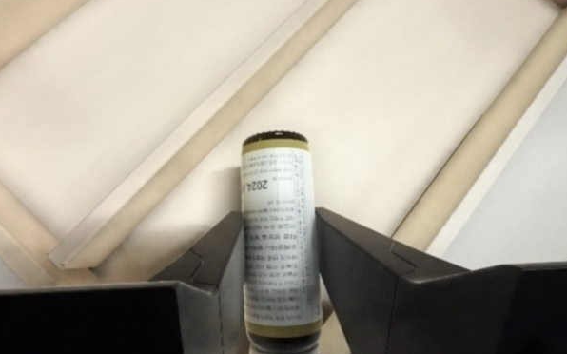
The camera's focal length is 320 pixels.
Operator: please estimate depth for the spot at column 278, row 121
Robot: 139 millimetres
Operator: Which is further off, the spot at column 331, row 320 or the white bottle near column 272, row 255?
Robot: The spot at column 331, row 320
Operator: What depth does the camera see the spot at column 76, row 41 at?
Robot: 129 millimetres
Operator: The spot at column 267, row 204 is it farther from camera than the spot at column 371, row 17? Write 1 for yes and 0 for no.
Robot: 0
